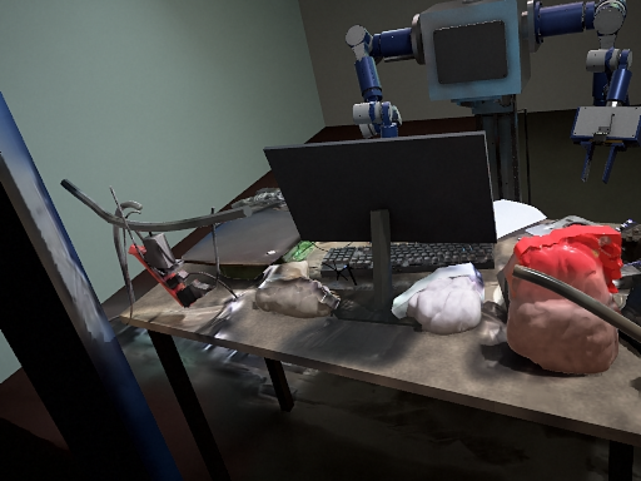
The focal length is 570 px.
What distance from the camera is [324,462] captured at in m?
1.914

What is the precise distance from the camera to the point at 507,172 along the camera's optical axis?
2116 millimetres

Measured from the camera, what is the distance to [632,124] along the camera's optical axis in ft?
4.384

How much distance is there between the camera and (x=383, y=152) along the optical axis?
3.882ft

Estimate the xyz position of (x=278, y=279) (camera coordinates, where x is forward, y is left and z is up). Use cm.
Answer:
(140.3, 10.4, -9.8)

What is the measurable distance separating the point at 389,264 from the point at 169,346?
0.690 metres

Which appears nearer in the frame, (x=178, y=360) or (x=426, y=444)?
(x=178, y=360)

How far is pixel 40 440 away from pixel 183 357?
2.160 ft

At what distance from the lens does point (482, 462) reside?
1.781 m

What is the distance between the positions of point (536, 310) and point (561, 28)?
981 millimetres

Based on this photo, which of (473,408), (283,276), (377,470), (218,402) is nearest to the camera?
(283,276)

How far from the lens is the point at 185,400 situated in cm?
165.3

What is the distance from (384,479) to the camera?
1.805 metres

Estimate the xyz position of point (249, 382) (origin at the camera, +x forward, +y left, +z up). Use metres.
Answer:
(2.368, 0.296, -0.595)

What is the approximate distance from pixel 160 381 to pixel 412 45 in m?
1.750

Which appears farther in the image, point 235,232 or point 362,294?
point 235,232

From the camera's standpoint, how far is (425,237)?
131.0cm
